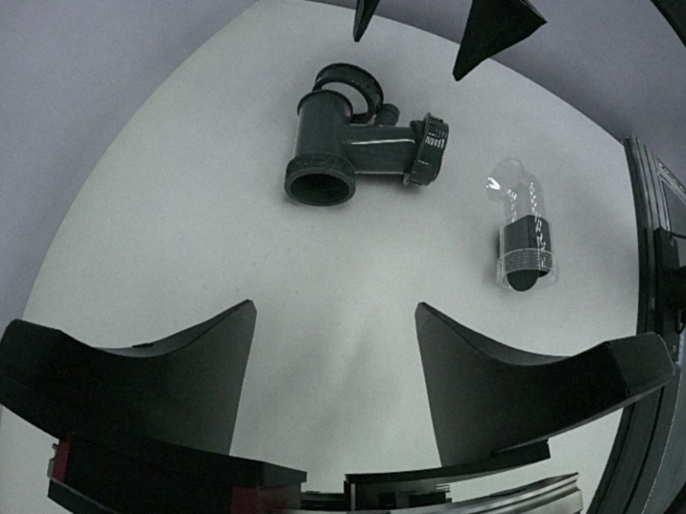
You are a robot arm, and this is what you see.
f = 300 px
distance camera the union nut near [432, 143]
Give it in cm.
That's 22.1 cm.

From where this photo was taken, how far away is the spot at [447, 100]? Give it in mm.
I'd say 320 mm.

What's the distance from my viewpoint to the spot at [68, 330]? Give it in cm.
Looks like 20.9 cm.

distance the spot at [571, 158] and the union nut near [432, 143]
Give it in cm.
Roughly 26.2 cm in a straight line.

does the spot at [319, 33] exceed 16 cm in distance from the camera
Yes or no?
yes

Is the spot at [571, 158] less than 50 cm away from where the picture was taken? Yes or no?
yes

